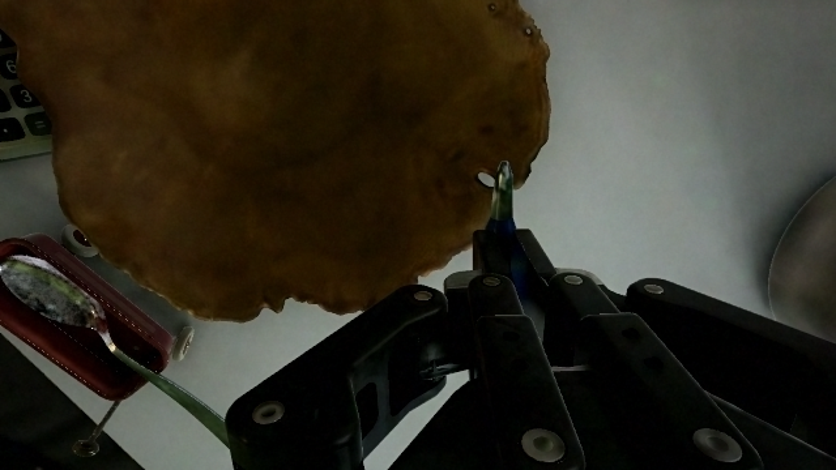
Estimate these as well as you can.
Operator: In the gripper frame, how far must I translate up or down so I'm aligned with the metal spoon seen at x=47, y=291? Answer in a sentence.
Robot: The vertical component of the metal spoon seen at x=47, y=291's offset from the gripper axis, in the wrist image, is 58 millimetres down.
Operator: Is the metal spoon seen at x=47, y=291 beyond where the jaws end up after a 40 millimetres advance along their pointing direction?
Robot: yep
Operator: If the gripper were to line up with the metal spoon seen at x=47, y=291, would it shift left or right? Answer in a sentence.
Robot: With respect to the fingers, the metal spoon seen at x=47, y=291 is located on the left.
